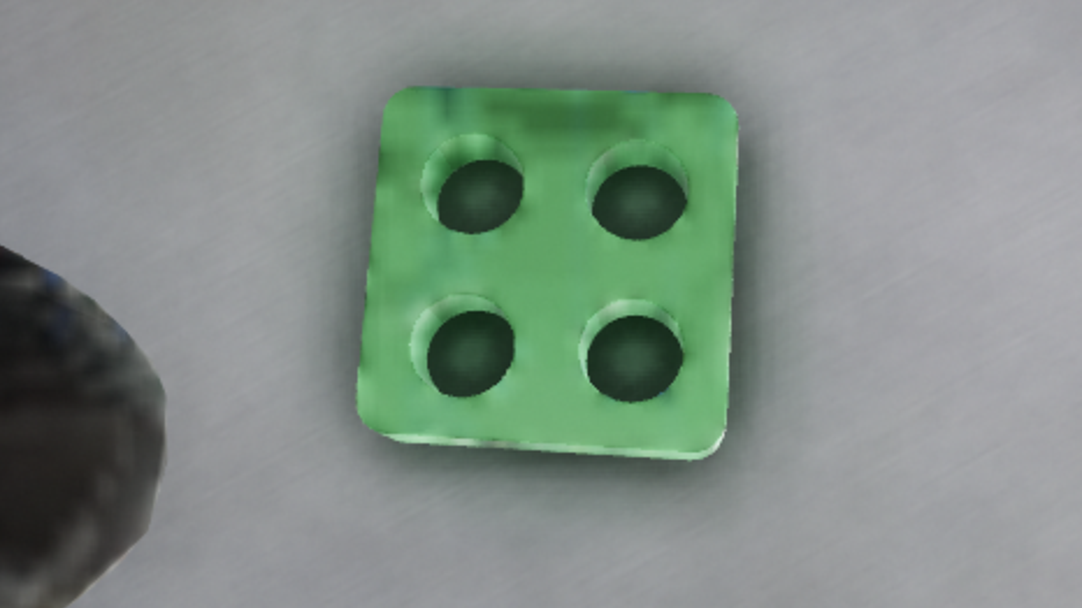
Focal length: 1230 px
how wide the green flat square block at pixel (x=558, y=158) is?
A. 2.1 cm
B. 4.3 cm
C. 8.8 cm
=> B
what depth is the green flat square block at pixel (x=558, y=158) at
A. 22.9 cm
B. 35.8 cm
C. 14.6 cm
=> C
